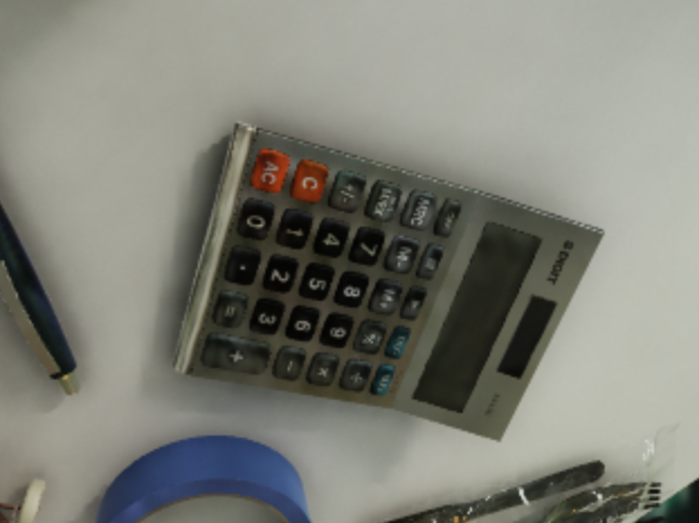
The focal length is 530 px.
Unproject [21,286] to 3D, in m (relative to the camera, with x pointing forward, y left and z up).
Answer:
(0.173, 0.111, -0.008)

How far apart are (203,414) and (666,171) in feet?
0.732

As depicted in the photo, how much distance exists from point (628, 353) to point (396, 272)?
0.474 ft

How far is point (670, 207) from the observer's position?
244 mm

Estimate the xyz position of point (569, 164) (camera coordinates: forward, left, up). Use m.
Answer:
(0.221, -0.089, 0.041)

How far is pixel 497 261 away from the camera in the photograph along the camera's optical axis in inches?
8.15

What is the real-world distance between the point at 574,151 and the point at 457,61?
0.065m

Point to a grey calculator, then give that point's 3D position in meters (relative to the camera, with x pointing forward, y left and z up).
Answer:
(322, 319), at (0.206, 0.011, -0.021)

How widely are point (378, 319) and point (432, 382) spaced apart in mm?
38

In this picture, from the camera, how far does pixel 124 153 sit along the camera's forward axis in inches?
6.90

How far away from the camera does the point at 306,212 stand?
18.6cm

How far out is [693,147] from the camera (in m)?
0.233

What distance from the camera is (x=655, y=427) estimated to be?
0.303 meters

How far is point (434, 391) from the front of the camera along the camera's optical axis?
8.93 inches

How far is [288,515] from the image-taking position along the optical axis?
0.751 ft
